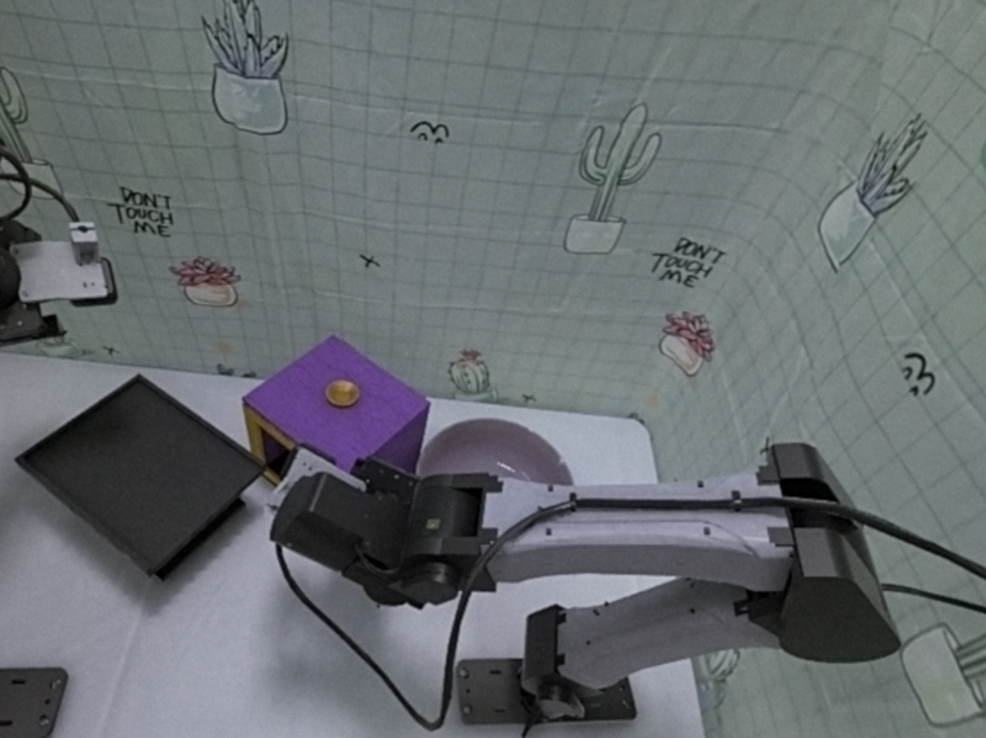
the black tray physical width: 21.8 cm
